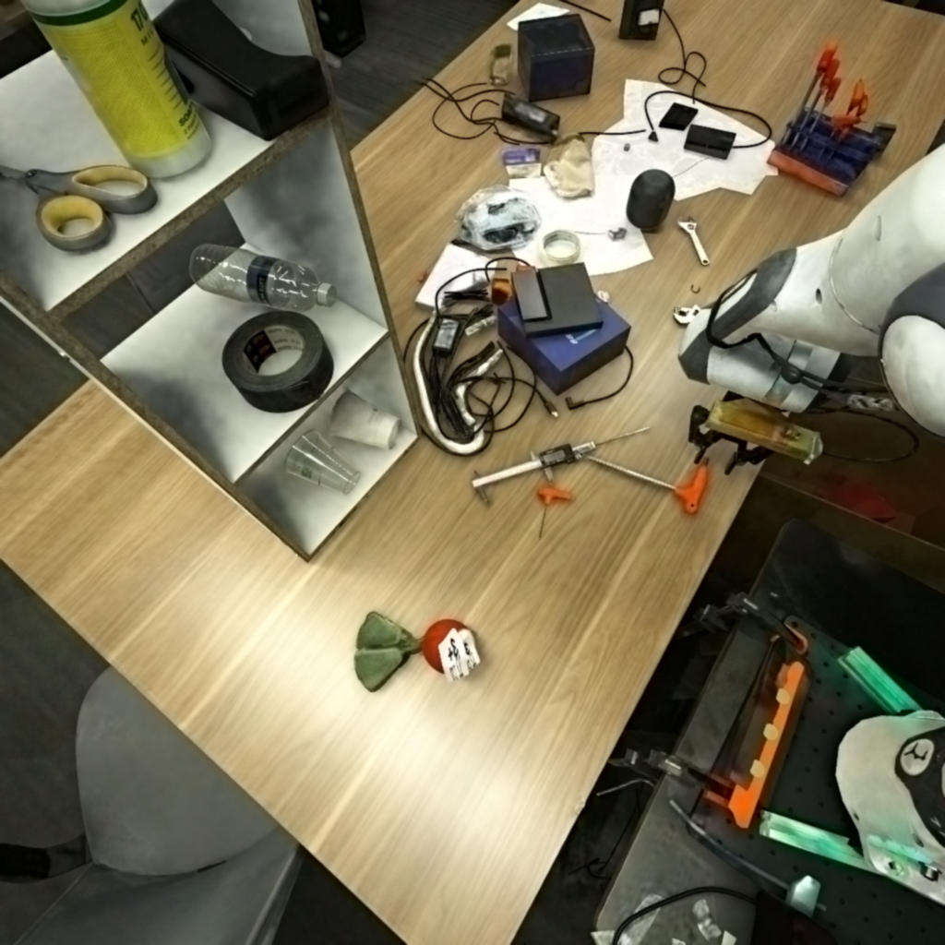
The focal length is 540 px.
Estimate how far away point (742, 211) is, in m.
1.25
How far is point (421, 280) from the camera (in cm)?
119.6
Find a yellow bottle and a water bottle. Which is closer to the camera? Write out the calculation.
Yellow bottle: pixel (161, 113), depth ≈ 40.1 cm
Water bottle: pixel (246, 280), depth ≈ 72.2 cm
Depths: 40.1 < 72.2
Closer to the camera: yellow bottle
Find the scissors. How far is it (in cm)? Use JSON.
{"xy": [60, 207], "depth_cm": 41.5}
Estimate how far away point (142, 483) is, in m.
1.01
